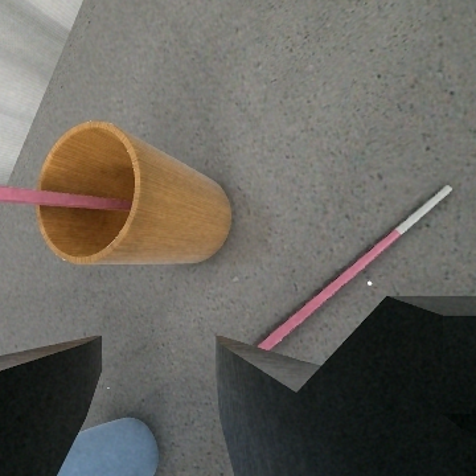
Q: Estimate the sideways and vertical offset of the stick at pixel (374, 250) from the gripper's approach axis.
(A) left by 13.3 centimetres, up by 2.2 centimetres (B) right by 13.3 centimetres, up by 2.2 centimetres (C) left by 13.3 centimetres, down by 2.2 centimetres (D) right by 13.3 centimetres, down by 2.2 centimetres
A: B
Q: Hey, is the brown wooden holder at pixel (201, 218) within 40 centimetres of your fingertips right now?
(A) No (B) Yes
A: B
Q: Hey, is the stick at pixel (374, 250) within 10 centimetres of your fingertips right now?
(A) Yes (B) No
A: B
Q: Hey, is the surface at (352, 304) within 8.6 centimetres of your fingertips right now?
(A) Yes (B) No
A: B
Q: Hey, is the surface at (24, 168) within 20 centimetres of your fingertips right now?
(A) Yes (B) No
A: B
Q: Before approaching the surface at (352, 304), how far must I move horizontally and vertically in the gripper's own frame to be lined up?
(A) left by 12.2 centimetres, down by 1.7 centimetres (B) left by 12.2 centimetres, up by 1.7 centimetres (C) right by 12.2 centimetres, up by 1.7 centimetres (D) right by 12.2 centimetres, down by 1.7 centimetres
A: D
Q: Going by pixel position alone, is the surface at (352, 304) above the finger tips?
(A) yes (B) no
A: A
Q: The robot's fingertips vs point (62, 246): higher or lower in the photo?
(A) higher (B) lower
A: B
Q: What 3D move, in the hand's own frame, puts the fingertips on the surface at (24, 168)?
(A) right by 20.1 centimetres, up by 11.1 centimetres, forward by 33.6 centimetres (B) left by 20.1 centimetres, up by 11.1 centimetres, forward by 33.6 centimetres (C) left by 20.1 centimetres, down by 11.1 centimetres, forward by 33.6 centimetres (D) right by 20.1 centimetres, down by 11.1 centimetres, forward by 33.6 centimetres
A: B
